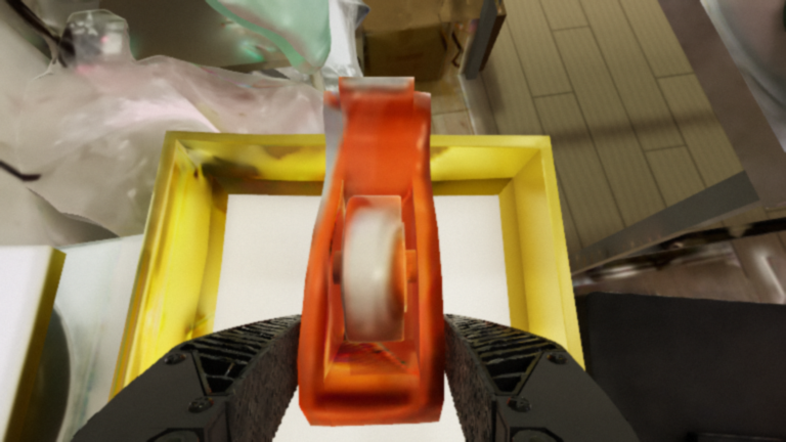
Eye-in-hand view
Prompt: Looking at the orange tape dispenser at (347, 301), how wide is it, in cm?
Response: 4.6 cm

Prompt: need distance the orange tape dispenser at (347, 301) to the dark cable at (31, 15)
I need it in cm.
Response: 64.1 cm

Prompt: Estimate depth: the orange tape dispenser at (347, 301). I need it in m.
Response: 0.115 m

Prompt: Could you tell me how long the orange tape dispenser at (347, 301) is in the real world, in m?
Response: 0.130 m

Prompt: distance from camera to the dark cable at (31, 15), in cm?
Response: 47.4 cm

